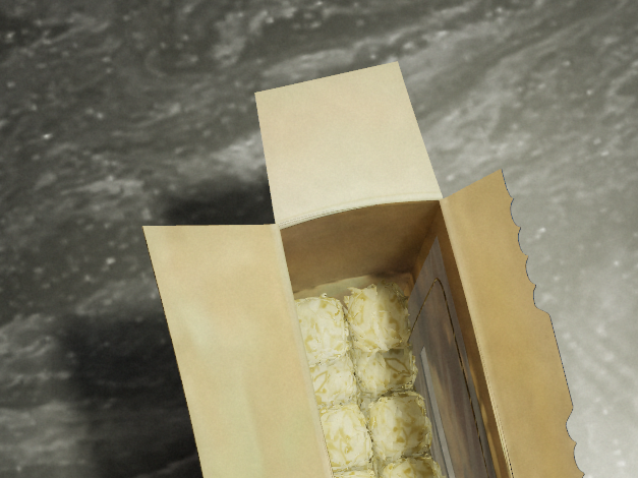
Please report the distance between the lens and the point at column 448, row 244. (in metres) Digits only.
0.501
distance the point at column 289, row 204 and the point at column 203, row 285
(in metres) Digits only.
0.038
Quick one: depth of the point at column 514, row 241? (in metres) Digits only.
0.483
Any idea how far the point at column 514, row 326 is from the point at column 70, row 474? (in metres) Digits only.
0.186
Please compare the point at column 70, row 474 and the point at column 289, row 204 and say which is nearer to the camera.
point at column 289, row 204
